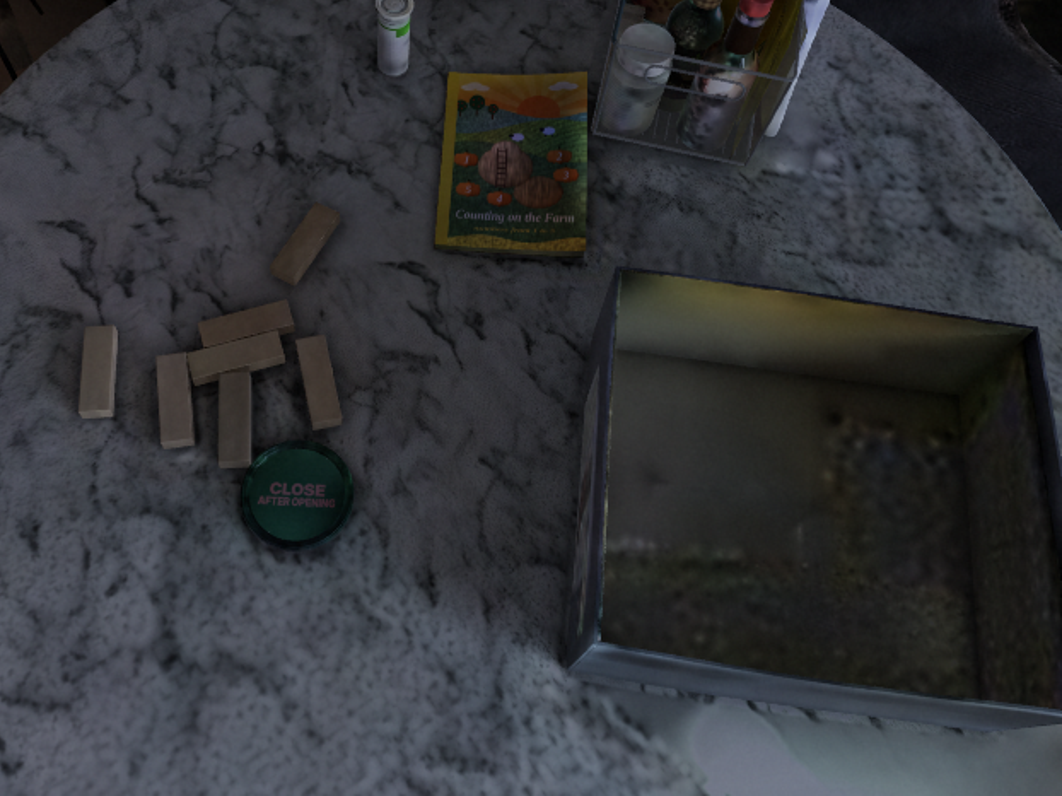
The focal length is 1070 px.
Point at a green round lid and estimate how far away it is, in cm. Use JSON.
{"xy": [294, 484], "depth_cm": 82.0}
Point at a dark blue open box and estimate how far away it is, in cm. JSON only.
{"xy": [835, 537], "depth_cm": 81.0}
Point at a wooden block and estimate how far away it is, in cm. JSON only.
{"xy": [303, 250], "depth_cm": 90.6}
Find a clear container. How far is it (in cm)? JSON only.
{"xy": [668, 130], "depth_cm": 95.3}
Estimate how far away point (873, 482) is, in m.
0.831
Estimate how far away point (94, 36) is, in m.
1.031
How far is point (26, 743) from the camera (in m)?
0.735
